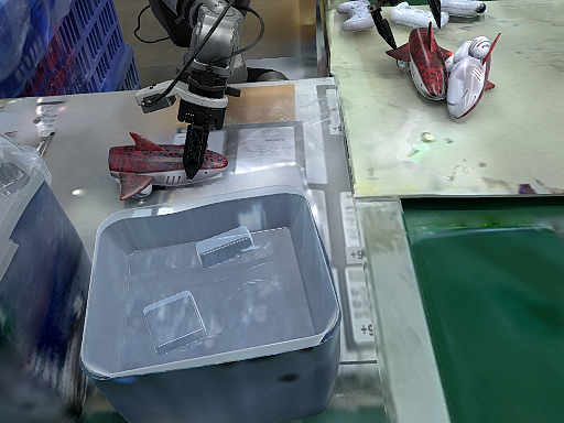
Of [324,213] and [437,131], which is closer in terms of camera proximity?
[324,213]

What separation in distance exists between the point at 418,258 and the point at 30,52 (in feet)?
3.08

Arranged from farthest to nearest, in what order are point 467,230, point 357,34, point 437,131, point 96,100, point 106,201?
1. point 357,34
2. point 96,100
3. point 437,131
4. point 106,201
5. point 467,230

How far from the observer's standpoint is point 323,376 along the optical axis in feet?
1.40

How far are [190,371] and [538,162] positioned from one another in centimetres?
58.1

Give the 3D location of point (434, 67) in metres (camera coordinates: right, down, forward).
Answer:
(0.246, -0.232, 0.813)

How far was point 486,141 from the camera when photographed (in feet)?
2.47

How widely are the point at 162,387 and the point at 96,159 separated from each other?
1.645 ft

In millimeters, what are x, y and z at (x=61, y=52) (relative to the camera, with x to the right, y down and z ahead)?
(-570, -411, 1299)

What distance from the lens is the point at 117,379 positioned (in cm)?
37.6

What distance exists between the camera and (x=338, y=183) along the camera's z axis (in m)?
0.72

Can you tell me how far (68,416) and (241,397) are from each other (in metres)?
0.18

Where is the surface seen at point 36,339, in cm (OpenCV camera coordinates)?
(-21.1, 11.0, 43.2)

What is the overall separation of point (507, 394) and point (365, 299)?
17.3 centimetres

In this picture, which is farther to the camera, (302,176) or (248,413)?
(302,176)

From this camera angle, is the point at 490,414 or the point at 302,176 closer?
the point at 490,414

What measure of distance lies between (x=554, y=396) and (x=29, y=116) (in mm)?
900

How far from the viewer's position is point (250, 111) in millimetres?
860

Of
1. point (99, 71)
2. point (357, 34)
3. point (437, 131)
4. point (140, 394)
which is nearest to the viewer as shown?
point (140, 394)

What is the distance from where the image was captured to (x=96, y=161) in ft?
2.60

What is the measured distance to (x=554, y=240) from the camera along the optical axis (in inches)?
25.71

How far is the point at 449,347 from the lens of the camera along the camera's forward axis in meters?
0.56

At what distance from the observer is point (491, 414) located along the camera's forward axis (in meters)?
0.50
